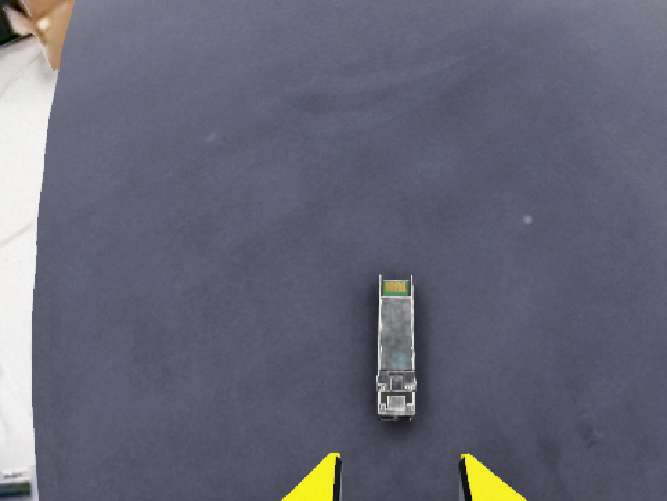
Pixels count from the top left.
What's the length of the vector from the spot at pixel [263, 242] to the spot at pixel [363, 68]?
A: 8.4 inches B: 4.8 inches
B
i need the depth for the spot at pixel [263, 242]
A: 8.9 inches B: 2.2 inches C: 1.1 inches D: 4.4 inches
A
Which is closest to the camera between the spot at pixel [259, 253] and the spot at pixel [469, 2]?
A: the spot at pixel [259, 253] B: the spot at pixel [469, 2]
A
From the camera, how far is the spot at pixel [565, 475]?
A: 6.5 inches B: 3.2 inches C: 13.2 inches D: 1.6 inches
A
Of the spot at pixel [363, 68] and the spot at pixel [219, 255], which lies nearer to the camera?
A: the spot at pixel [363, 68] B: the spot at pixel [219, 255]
B
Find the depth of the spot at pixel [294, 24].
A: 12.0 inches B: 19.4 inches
A
